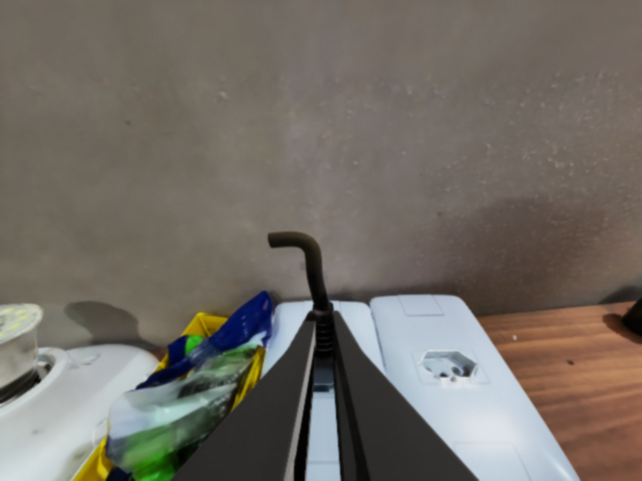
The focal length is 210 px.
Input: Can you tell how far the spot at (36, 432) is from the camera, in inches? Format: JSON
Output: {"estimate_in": 4.5}
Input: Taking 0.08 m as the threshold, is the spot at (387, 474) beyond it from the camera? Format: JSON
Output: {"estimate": false}
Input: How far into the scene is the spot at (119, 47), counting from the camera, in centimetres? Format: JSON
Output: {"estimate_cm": 8.1}
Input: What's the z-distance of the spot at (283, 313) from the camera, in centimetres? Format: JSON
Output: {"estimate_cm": 17.0}
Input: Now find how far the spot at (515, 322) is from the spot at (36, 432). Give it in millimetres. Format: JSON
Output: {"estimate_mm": 377}
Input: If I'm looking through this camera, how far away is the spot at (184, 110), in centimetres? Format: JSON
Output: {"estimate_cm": 9.5}
